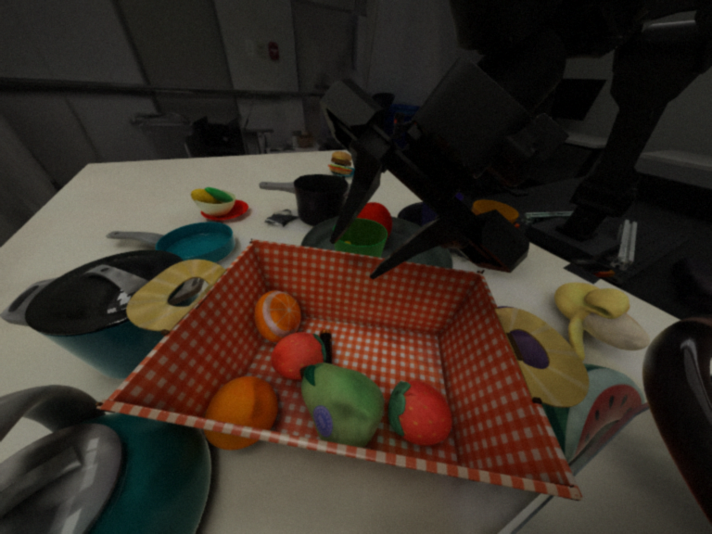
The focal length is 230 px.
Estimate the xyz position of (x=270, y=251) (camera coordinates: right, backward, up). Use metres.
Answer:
(-0.100, -0.265, 0.018)

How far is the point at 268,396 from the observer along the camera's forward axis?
0.199 metres

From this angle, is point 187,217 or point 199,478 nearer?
point 199,478

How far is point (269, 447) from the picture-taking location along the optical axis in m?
0.198

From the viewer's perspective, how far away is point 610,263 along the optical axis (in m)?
0.509

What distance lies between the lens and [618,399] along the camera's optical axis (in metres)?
0.212

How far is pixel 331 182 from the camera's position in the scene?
0.531 meters

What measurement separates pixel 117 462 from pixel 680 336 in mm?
269

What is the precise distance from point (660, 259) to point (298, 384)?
2.916ft

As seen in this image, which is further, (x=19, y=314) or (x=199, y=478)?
(x=19, y=314)

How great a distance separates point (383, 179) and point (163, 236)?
2.038 ft

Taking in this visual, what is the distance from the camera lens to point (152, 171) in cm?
68.6

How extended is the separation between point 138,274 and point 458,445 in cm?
33.1

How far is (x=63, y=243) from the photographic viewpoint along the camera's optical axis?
39.6 cm

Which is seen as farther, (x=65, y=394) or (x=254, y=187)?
(x=254, y=187)

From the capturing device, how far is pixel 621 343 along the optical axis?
261 millimetres

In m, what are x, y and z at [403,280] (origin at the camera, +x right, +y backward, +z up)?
(0.054, -0.260, -0.015)
